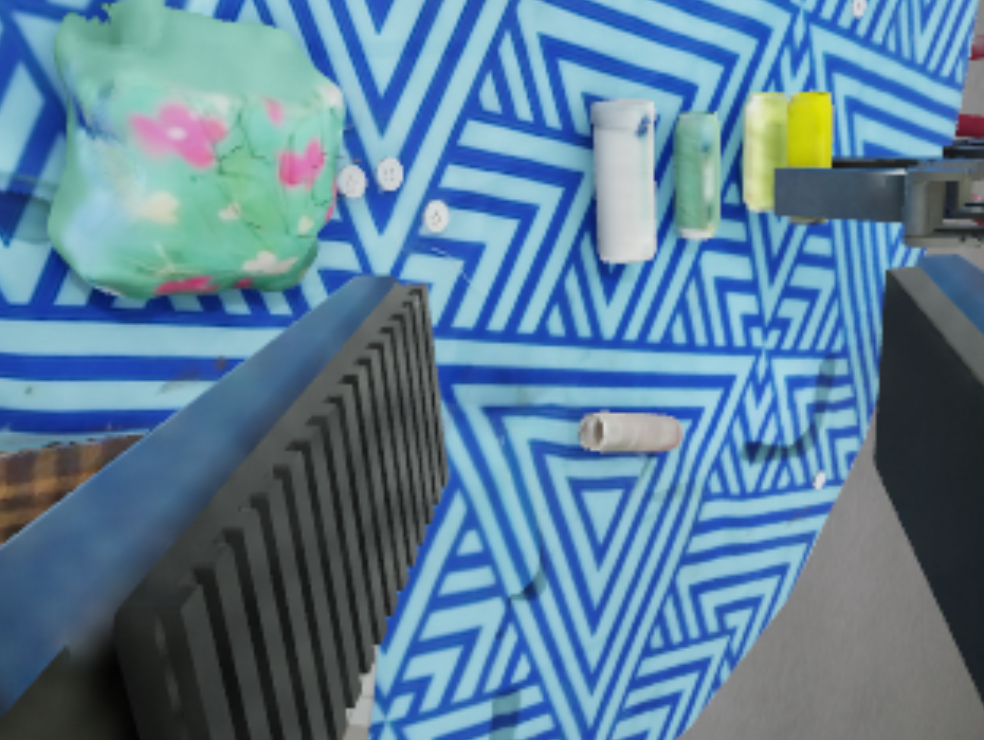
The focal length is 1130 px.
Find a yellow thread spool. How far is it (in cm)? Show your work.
Pixel: (807, 122)
Edges: (809, 92), (809, 167)
Span in pixels = 167 - 92 = 75 px
True span: about 3.2 cm
Distance = focal length * true span / span in pixels = 1130 * 3.2 / 75 = 48.2 cm
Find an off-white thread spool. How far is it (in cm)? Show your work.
Pixel: (614, 157)
Edges: (621, 99), (625, 263)
Span in pixels = sqrt((625 - 621)^2 + (263 - 99)^2) = 164 px
True span: about 6.8 cm
Distance = focal length * true span / span in pixels = 1130 * 6.8 / 164 = 46.9 cm
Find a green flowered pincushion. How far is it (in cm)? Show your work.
Pixel: (141, 109)
Edges: (192, 294), (202, 13)
Span in pixels = sqrt((202 - 192)^2 + (294 - 13)^2) = 281 px
True span: about 8.7 cm
Distance = focal length * true span / span in pixels = 1130 * 8.7 / 281 = 35.0 cm
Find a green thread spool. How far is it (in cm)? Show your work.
Pixel: (703, 147)
Edges: (696, 111), (696, 237)
Span in pixels = 237 - 111 = 126 px
True span: about 5.7 cm
Distance = focal length * true span / span in pixels = 1130 * 5.7 / 126 = 51.1 cm
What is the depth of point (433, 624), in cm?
49.8
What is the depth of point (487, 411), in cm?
49.0
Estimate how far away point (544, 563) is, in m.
0.544
